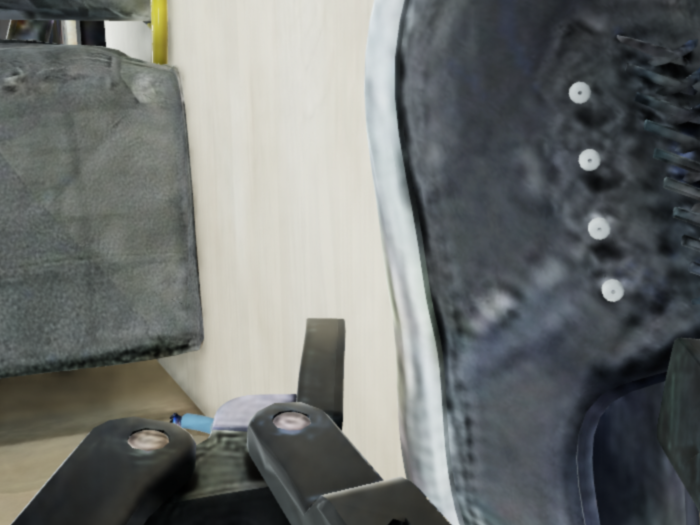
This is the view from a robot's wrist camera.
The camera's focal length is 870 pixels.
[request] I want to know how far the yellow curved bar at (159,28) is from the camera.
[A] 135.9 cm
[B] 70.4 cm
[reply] [B]
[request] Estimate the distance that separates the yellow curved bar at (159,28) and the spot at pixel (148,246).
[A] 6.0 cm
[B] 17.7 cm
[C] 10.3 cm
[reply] [B]
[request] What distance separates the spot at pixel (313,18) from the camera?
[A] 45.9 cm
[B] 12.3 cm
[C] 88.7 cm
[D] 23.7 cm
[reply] [A]
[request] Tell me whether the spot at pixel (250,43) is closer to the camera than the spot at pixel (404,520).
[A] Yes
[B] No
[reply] [B]
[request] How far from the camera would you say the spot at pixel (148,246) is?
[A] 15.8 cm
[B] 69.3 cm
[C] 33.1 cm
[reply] [B]
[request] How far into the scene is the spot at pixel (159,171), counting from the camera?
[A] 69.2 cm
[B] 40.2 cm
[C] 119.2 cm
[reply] [A]
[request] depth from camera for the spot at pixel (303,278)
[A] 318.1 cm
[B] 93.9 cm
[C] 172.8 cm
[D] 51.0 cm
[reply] [D]
